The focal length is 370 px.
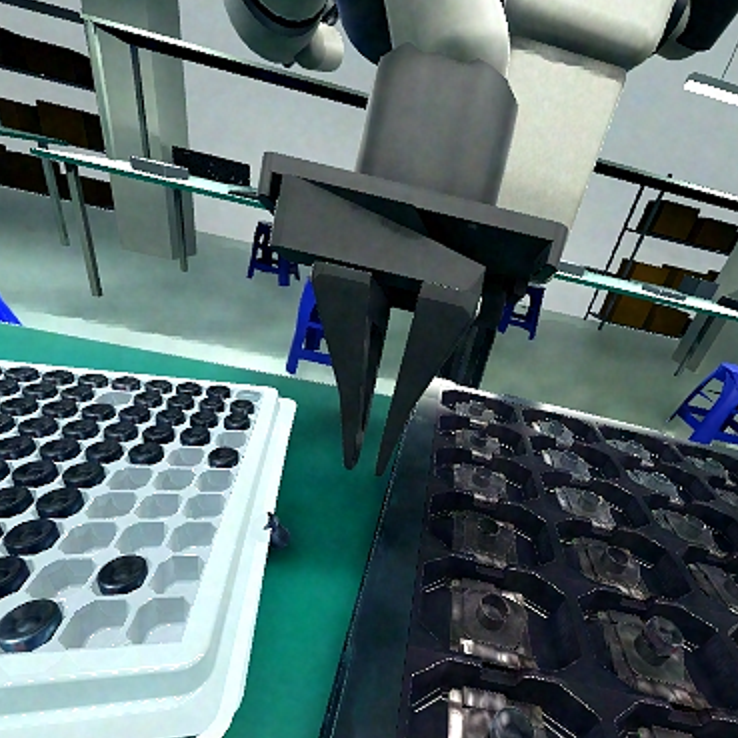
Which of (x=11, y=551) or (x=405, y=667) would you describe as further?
(x=11, y=551)

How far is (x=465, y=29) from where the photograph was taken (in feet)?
0.408

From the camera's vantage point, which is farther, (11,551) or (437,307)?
(11,551)

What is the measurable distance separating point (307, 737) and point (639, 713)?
0.435ft

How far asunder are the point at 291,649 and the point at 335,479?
0.112 metres

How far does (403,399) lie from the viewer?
0.136 metres

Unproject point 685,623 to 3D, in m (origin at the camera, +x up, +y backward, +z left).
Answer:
(-0.133, -0.157, -0.168)

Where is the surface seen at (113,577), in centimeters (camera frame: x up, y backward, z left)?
(-7.7, -14.3, 9.0)

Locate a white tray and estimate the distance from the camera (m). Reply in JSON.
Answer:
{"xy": [201, 591], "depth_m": 0.141}

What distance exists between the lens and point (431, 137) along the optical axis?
5.04 inches

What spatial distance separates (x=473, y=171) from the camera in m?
0.130

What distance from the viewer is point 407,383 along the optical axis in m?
0.133

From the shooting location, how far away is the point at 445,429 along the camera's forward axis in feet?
1.058

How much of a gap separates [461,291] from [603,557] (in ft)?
0.627

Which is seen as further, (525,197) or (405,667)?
(525,197)

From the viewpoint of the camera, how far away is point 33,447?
0.203m

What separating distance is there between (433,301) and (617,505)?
249 mm

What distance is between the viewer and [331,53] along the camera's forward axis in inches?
15.13
